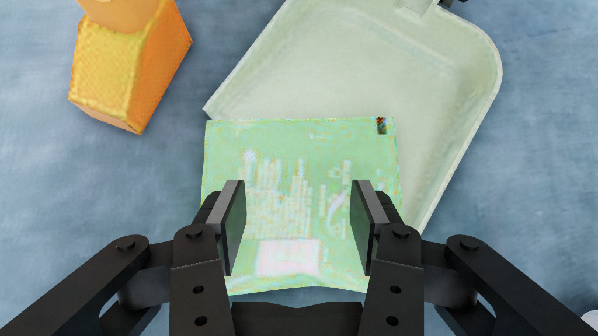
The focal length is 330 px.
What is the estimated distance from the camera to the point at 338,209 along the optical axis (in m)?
0.158

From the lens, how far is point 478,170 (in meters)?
0.174

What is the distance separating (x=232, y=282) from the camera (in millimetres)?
147

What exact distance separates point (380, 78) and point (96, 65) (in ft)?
0.473

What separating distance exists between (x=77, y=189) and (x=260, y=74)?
4.40 inches

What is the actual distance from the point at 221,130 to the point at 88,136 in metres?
0.071

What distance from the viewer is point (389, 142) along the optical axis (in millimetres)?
170

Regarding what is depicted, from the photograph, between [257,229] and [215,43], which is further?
[215,43]

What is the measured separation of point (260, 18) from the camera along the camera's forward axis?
199 mm

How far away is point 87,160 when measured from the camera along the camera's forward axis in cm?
17.2

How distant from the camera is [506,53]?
0.195 m

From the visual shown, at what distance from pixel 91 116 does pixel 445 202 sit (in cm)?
19.1

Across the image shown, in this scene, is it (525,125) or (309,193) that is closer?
(309,193)

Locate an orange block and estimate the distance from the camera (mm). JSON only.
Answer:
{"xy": [124, 74], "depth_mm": 153}

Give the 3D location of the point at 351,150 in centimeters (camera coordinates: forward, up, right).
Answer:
(16.9, 0.9, 2.7)

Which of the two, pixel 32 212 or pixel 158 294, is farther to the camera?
pixel 32 212

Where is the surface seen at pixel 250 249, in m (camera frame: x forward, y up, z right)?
(0.151, -0.037, -0.022)

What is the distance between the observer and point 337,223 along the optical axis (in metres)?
0.156
